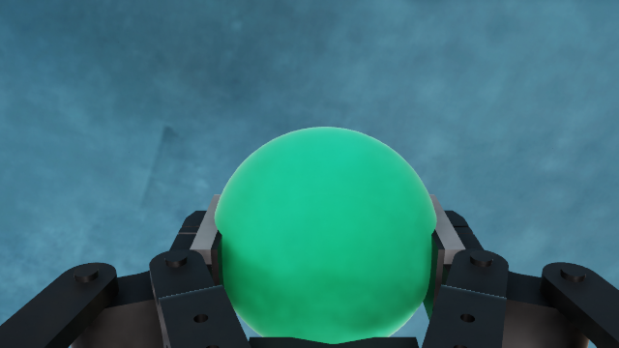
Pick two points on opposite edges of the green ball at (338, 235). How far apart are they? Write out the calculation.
True span ≈ 5.4 cm
Endpoints: (215, 223), (431, 245)
Span in the image = √((431 − 215)² + (245 − 223)²) = 217 px
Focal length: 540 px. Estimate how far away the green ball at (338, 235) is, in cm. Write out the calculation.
Distance from the camera = focal length × true span / span in the image = 540 × 5.4 / 217 = 13.4 cm
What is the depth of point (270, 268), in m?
0.124
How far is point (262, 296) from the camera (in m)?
0.127
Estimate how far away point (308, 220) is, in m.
0.123
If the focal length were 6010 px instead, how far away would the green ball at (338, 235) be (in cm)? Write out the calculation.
Distance from the camera = focal length × true span / span in the image = 6010 × 5.4 / 217 = 149.6 cm
